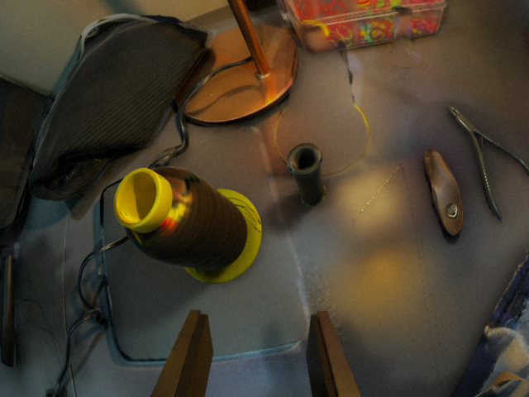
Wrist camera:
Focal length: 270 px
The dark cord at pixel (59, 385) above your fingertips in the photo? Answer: no
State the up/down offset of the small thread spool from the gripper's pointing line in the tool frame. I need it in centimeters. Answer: up by 6
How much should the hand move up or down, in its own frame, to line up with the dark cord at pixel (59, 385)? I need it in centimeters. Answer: down by 17
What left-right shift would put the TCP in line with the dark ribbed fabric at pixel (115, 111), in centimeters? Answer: left by 14
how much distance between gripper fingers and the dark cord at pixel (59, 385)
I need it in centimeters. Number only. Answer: 29
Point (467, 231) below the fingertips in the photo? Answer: no
